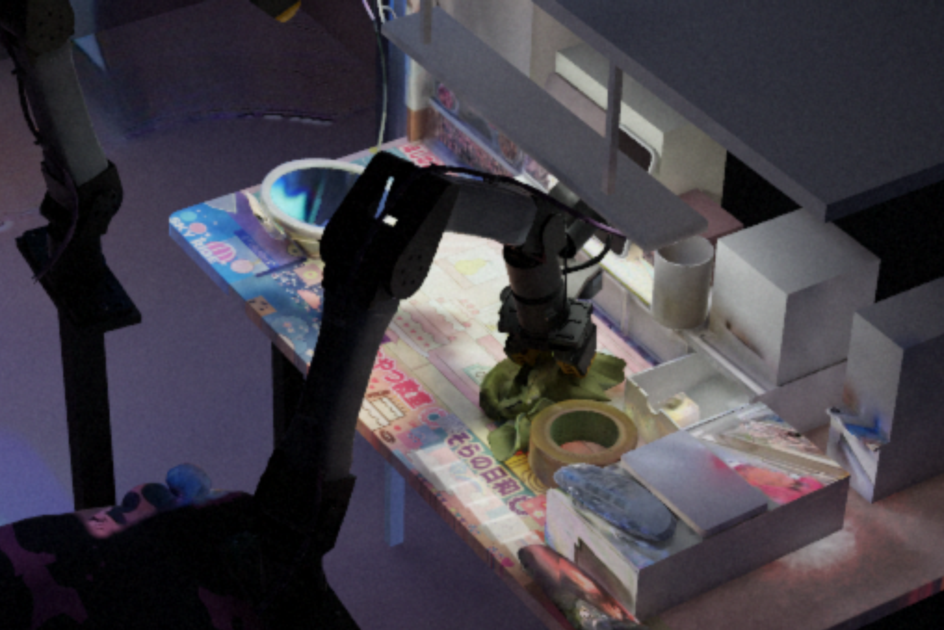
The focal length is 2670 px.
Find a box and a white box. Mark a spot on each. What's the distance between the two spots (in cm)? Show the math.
Box: pixel (699, 485), depth ≈ 272.3 cm
White box: pixel (772, 285), depth ≈ 281.1 cm
Gap in the image plane ≈ 22.5 cm
Depth gap = 281.1 − 272.3 = 8.8 cm
Total distance = √(gap in the image plane² + depth gap²) = √(22.5² + 8.8²) = 24.2 cm
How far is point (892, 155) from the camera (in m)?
2.418
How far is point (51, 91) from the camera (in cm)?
296.2
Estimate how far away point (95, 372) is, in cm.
322.6
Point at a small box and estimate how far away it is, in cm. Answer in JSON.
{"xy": [746, 437], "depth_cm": 280.2}
